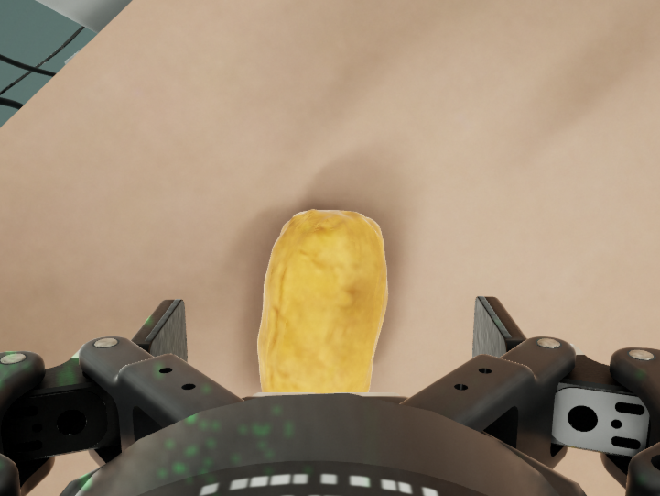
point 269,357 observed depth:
0.245 meters
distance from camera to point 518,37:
0.265 meters
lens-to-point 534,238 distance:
0.273 meters
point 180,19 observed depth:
0.267 meters
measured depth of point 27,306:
0.282 meters
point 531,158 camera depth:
0.270 meters
